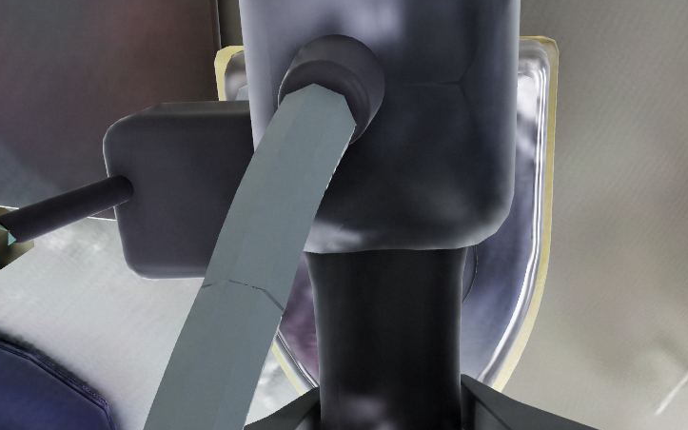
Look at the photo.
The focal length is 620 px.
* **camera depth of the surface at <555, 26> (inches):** 10
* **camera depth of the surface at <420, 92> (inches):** 3
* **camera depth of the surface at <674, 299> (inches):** 12
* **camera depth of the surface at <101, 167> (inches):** 11
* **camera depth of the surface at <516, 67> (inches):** 4
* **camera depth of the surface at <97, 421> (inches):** 13
